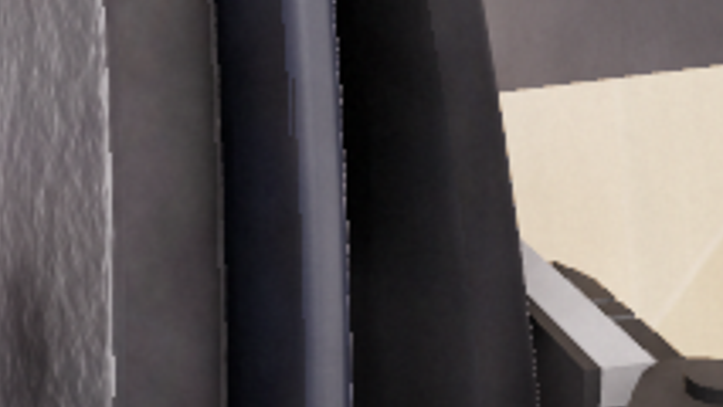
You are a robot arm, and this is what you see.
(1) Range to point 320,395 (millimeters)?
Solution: 121 mm
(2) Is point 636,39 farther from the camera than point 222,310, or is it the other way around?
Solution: point 636,39
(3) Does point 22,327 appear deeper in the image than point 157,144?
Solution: yes
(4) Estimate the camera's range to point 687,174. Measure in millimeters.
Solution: 1015 mm
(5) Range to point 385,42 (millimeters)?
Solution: 125 mm
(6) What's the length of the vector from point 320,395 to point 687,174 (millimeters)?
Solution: 928 mm
